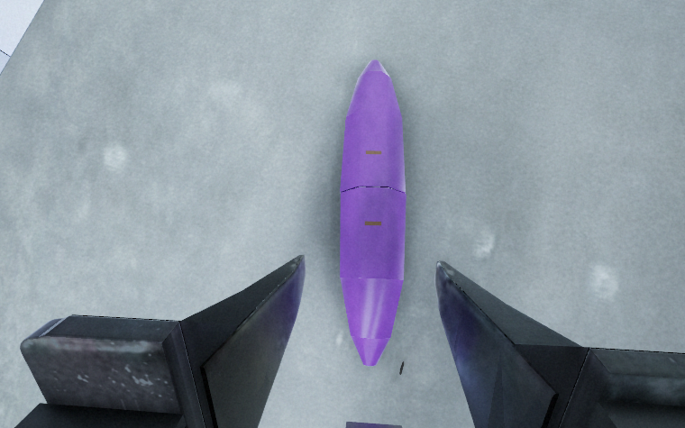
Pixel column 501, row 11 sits 20.9cm from the camera.
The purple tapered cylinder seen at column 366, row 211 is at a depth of 15.2cm.
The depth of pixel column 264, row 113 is 20.5cm.
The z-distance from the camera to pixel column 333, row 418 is 16.5cm.
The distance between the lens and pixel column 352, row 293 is 15.0cm.
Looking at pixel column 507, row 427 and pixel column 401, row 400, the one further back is pixel column 401, row 400.
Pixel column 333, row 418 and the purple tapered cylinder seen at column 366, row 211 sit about 11.0cm from each other.
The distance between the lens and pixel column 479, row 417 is 8.9cm.
